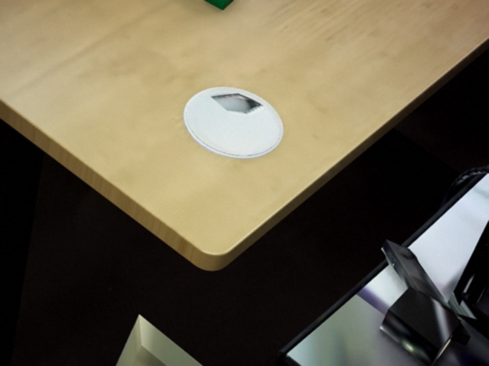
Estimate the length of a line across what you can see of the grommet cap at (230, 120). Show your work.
True size ≈ 8.9 cm
Edge pixels: (187, 106), (279, 136)
Size in pixels = sqrt((279 - 187)^2 + (136 - 106)^2) = 97 px
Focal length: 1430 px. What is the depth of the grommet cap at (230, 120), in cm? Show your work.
Depth = focal length * true size / size in pixels = 1430 * 8.9 / 97 = 131.2 cm
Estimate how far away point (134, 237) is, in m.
2.25
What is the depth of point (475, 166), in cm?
253.5
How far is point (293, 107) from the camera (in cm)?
135.2
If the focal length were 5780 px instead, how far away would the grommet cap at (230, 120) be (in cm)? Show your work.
Depth = focal length * true size / size in pixels = 5780 * 8.9 / 97 = 530.3 cm
